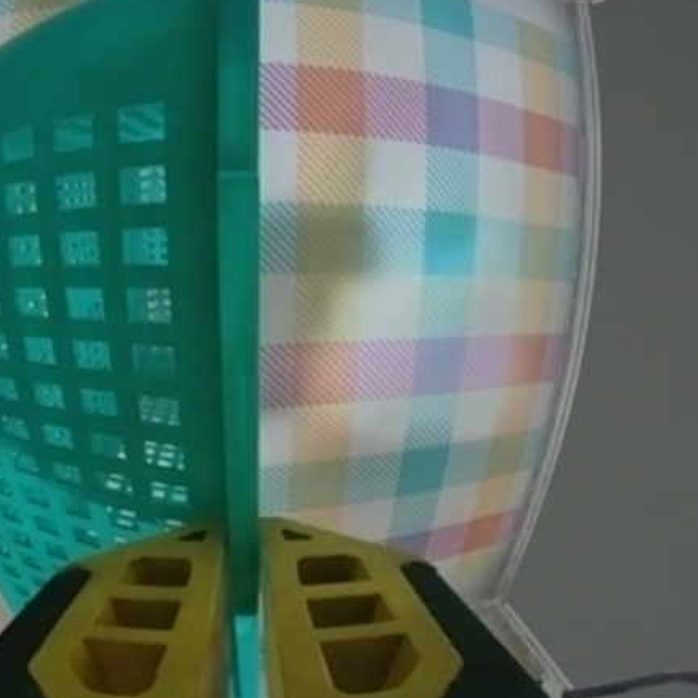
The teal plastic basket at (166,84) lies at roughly 6 centimeters from the camera.
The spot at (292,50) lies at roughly 46 centimeters from the camera.
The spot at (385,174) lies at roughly 54 centimeters from the camera.
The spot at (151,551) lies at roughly 6 centimeters from the camera.
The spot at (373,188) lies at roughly 54 centimeters from the camera.
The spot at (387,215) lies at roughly 56 centimeters from the camera.
